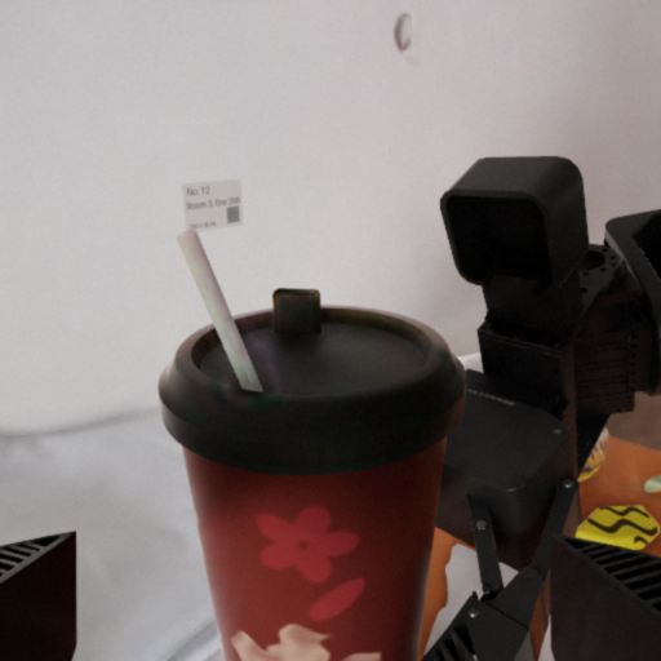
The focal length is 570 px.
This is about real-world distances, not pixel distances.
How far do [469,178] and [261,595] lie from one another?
0.552 ft

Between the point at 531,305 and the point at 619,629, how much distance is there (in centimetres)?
17.5

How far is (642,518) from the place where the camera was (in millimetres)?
469

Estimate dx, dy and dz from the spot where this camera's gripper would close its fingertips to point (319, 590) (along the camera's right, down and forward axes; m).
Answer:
(0.001, 0.016, 0.016)

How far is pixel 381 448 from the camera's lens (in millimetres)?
135

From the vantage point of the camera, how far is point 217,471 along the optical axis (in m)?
0.15

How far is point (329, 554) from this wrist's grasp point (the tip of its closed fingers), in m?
0.01

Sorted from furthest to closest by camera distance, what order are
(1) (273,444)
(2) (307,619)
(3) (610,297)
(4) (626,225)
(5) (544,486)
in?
1. (4) (626,225)
2. (3) (610,297)
3. (5) (544,486)
4. (2) (307,619)
5. (1) (273,444)

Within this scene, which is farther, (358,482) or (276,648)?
(276,648)

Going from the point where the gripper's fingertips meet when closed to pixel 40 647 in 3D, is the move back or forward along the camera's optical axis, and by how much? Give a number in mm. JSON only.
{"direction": "back", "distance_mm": 37}

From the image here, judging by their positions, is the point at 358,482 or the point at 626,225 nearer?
the point at 358,482

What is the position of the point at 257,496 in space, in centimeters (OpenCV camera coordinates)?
(-1.8, 4.2, 14.3)

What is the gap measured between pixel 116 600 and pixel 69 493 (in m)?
0.14

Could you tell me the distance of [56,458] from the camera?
1.604ft

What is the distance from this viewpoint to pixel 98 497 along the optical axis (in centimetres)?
46.1

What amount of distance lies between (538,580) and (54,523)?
347 mm

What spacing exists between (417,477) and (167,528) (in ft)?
1.11

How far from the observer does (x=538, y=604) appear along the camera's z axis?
197 mm

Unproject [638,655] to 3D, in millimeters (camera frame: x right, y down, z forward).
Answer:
(45, 47, 83)

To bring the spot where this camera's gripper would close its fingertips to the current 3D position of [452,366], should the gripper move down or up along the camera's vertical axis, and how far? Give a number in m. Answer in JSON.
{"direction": "up", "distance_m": 0.044}

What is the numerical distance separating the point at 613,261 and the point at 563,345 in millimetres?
71

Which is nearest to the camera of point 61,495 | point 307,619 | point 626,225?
point 307,619

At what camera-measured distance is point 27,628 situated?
0.10 meters

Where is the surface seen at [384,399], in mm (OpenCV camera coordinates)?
(13, 17, 137)

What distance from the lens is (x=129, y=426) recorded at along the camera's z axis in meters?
0.55

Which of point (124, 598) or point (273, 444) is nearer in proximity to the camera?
point (273, 444)

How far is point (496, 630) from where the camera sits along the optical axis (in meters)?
0.19
